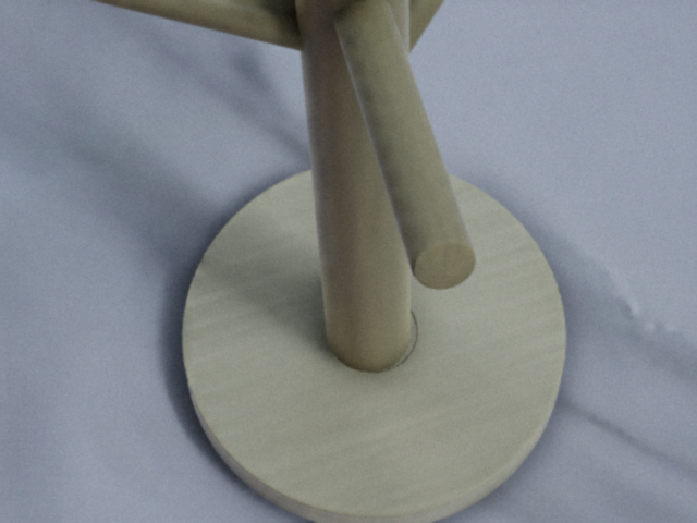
(1) Would you say point (223, 62) sits under 130 centimetres away from the camera? Yes or no?
Solution: Yes
(2) Depth to the wooden mug tree stand at (386, 301), please. Roughly is fine.
Solution: Around 49 centimetres
(3) Estimate depth: point (563, 479). Roughly is fine.
Solution: Around 52 centimetres
(4) what depth is point (570, 50) at
Roughly is fine.
Solution: Around 57 centimetres
(5) Less than 30 centimetres between the lens and point (573, 415)? Yes or no?
Solution: No
(6) What's the camera's distance to point (514, 418)? Roughly is fine.
Solution: Around 52 centimetres
(7) Please tell me the depth of point (220, 227) as seen from the camera. Roughly is fine.
Solution: Around 55 centimetres
(8) Does the gap between the lens and point (221, 258) exceed 70 centimetres? Yes or no?
Solution: No
